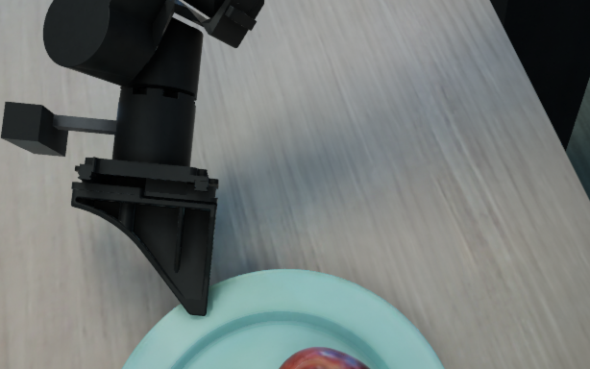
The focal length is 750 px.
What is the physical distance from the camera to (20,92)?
0.735 meters

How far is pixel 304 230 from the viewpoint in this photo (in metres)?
0.617

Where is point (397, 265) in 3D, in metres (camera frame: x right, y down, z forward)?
(0.079, 0.063, 0.592)

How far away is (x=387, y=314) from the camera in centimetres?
51.4

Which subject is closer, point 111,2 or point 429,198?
point 111,2

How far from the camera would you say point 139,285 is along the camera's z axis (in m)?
0.606

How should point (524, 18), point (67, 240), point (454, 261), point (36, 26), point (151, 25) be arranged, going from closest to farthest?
point (151, 25)
point (454, 261)
point (67, 240)
point (36, 26)
point (524, 18)

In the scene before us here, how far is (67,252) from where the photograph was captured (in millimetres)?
631

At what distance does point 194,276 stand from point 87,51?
174 mm

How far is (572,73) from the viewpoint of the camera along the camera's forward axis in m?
1.083

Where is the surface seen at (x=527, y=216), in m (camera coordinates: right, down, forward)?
(0.180, 0.025, 0.602)

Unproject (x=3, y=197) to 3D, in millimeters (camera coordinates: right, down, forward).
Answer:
(-266, 12, 669)

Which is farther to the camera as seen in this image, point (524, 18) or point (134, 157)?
point (524, 18)

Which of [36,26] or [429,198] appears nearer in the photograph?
[429,198]

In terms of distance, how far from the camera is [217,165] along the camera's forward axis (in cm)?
66.0

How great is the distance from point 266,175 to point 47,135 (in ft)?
0.662

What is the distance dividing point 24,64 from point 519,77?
48.4cm

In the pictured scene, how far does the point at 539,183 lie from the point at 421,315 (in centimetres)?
14.9

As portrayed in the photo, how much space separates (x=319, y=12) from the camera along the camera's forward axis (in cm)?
74.4

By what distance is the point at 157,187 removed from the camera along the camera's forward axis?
0.512 m

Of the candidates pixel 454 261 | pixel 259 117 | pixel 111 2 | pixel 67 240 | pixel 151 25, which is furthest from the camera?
pixel 259 117

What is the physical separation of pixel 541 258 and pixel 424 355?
144mm

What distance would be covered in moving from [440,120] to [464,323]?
0.604 feet
